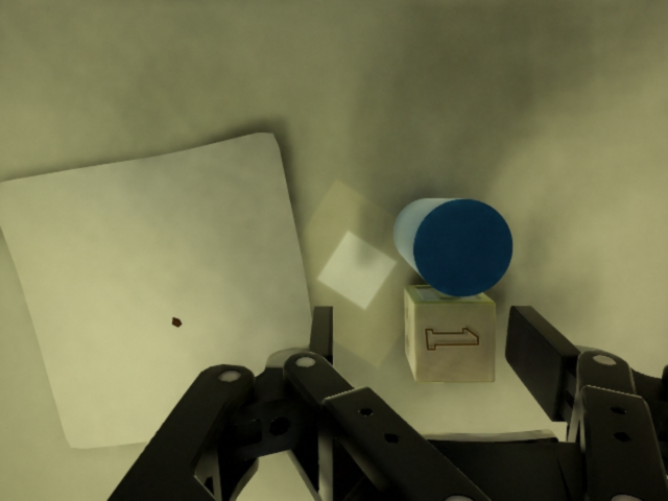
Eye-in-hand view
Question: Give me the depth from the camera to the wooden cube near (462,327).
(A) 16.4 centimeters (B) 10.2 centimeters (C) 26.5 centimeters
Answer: A

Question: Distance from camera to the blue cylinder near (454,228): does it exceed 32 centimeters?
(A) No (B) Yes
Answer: A

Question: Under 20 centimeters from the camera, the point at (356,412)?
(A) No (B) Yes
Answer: B

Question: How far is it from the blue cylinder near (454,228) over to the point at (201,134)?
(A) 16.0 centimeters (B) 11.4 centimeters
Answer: B

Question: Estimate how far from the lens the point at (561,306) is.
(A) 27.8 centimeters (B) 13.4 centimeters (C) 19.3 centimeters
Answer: C

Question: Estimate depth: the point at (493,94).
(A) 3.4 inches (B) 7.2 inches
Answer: B

